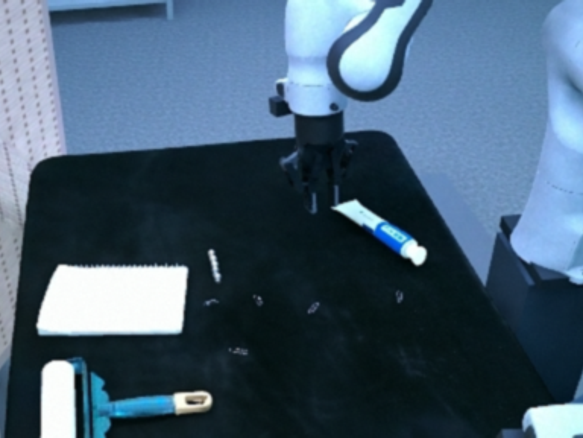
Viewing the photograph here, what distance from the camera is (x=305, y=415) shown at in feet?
3.462

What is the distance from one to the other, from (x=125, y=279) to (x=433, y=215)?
0.547m

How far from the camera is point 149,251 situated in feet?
4.349

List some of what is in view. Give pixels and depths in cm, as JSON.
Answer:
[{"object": "lint roller", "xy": [58, 379], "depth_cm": 103.7}, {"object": "white spiral notebook", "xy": [138, 304], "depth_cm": 120.8}]

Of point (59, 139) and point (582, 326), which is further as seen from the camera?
point (59, 139)

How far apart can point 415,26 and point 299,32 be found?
17.9 cm

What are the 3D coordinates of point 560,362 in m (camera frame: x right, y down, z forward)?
(0.461, 0.246, 1.405)

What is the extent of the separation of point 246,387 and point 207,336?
113 mm

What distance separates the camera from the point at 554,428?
528 millimetres

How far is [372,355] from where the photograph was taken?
1.148 m

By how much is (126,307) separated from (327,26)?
50.4cm

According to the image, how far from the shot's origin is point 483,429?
1046mm

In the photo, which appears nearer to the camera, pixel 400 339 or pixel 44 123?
pixel 400 339

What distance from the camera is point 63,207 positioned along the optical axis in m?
1.418

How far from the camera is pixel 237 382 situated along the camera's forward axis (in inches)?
43.25

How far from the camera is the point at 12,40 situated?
183.2 centimetres

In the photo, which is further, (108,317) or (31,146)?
(31,146)

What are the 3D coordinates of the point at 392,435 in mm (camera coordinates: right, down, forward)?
(128, 275, 1034)
